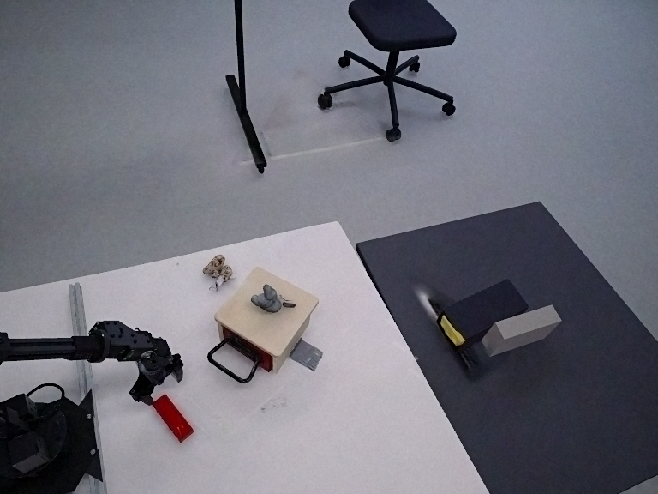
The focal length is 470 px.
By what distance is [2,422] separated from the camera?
0.651m

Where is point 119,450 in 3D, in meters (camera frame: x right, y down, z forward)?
(-0.371, 0.361, 0.826)

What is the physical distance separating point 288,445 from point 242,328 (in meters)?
0.231

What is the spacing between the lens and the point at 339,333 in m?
1.013

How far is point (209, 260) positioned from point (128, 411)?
368mm

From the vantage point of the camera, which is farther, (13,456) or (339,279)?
(339,279)

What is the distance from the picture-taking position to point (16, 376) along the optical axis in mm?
886

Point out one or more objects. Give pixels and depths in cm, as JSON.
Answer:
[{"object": "wooden cabinet", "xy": [286, 332], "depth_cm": 88.6}, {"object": "drawer", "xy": [246, 350], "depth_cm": 91.2}, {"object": "spotted plush toy", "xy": [214, 267], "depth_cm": 105.1}, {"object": "grey plush toy", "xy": [272, 303], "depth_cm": 89.0}, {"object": "red block", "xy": [169, 408], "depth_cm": 86.4}]

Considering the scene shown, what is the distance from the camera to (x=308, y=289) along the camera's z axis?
1.073 m

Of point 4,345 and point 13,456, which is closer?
point 4,345

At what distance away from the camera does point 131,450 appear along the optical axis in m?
0.828

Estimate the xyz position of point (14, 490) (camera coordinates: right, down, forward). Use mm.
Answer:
(-506, 393, 752)

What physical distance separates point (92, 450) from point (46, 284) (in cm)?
40.2

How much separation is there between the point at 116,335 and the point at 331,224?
0.639 m

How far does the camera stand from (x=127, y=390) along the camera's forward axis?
892mm

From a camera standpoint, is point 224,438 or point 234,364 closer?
point 224,438

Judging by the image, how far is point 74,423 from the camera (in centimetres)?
82.3

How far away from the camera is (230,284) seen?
1.061 metres
